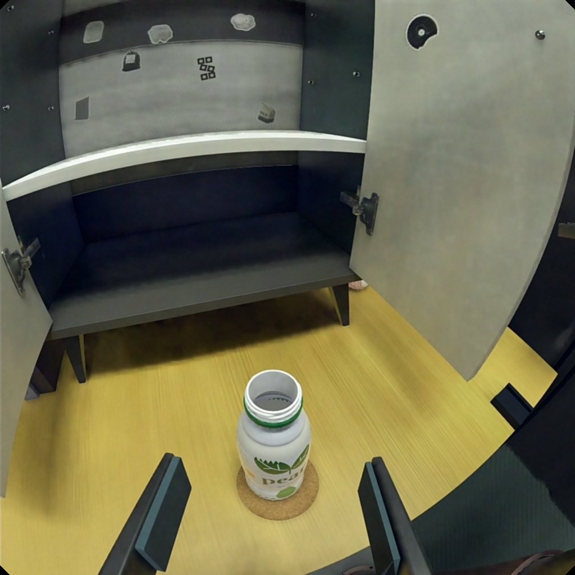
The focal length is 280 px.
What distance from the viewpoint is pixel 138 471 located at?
0.27m

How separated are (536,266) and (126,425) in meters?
0.52

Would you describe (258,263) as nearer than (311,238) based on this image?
Yes

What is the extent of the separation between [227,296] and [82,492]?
1.157 feet

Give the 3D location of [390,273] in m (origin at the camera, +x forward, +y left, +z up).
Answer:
(0.348, -0.137, 0.018)

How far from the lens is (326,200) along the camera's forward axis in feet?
1.70

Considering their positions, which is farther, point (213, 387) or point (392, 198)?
point (213, 387)

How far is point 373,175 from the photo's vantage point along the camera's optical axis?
1.101 ft

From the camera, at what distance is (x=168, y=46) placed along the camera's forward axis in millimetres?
357

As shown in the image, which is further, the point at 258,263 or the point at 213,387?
the point at 258,263

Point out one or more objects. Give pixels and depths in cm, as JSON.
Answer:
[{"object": "white drink bottle", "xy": [267, 413], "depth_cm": 15.5}]

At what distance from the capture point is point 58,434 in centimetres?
27.6

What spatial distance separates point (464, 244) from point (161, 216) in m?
0.57

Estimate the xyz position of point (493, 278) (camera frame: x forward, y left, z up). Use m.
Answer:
(0.205, -0.190, 0.008)

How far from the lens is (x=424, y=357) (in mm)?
453

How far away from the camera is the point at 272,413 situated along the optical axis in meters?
0.15

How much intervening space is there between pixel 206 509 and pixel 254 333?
315mm

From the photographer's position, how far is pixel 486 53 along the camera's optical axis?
133 mm
